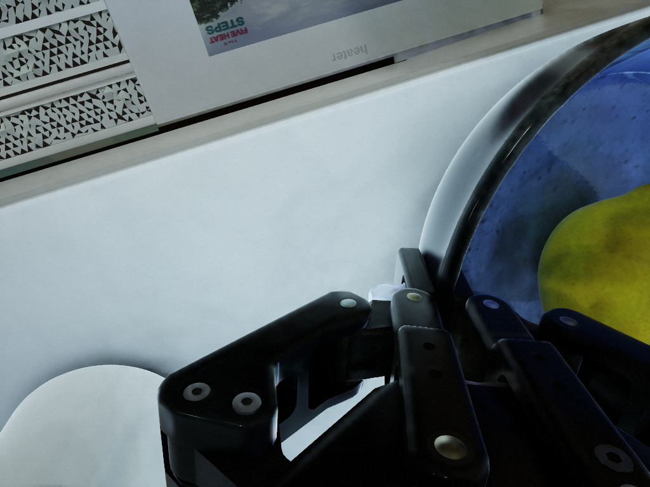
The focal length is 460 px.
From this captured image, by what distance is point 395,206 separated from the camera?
0.674 feet

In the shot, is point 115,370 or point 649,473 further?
point 115,370

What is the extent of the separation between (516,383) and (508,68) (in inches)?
5.77

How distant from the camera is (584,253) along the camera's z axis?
169 millimetres

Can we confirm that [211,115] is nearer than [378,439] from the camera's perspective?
No

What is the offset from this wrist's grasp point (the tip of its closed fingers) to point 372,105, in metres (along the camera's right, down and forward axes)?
(-0.017, -0.066, 0.014)

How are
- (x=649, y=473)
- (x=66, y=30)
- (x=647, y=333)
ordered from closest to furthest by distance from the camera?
(x=649, y=473), (x=647, y=333), (x=66, y=30)

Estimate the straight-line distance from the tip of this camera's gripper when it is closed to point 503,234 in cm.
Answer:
5.3

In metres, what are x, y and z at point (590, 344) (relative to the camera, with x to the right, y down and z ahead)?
(0.062, 0.024, 0.109)

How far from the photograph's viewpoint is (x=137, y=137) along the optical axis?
32.7 cm

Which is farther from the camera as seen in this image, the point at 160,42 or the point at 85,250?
the point at 160,42

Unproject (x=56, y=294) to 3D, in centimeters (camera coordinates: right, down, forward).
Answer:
(-10.9, 2.1, 18.7)

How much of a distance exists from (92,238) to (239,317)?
70mm

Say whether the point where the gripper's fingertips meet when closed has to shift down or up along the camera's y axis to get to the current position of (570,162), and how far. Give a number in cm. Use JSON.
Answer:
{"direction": "up", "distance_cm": 4.5}

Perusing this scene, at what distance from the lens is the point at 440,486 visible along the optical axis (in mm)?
67

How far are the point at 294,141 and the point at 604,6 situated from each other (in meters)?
0.268

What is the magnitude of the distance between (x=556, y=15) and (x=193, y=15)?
0.835 ft

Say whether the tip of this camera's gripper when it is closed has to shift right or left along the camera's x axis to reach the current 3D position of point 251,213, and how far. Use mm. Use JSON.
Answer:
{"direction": "left", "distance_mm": 67}

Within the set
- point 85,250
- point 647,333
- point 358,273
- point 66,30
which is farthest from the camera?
point 66,30

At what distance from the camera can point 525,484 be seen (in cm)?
7.3

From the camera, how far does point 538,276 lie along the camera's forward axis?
0.195 meters

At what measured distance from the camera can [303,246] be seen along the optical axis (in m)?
0.203

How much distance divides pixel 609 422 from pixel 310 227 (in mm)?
139

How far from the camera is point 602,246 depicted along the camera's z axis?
0.165 m

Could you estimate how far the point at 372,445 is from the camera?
0.079m

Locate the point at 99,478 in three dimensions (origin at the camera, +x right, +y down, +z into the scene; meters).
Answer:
(-0.069, 0.072, 0.141)
